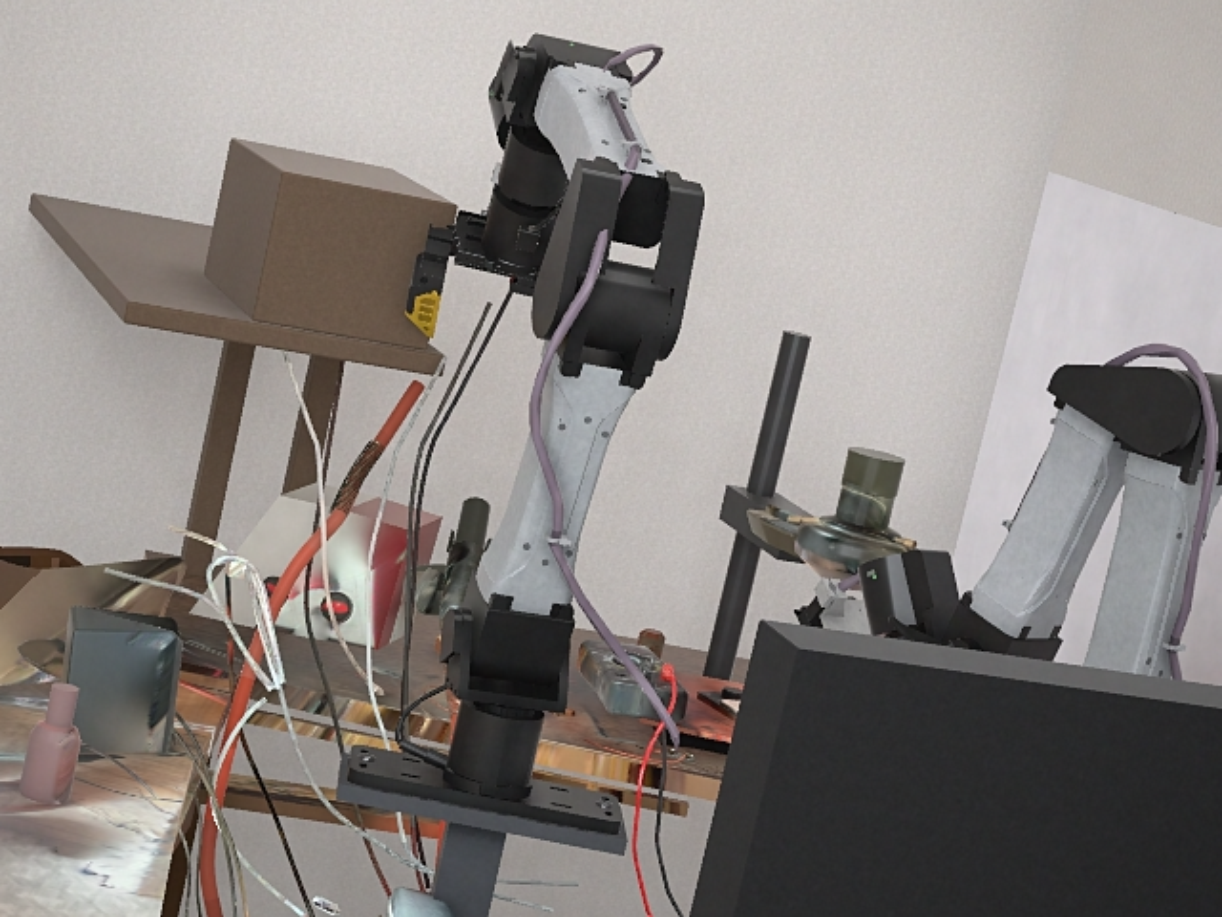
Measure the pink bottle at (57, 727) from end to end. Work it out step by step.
True span ~ 7.8 cm
Endpoints: (42, 802), (66, 684)
Apparent span = sqrt((66 - 42)**2 + (802 - 684)**2) = 120 px
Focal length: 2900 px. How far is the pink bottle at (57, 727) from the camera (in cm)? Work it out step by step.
Depth = focal length * true span / apparent span = 2900 * 7.8 / 120 = 188.5 cm
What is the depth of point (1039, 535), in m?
2.163
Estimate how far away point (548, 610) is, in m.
2.072
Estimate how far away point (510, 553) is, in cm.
205.2
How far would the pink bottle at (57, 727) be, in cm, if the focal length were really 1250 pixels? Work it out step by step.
Depth = focal length * true span / apparent span = 1250 * 7.8 / 120 = 81.2 cm
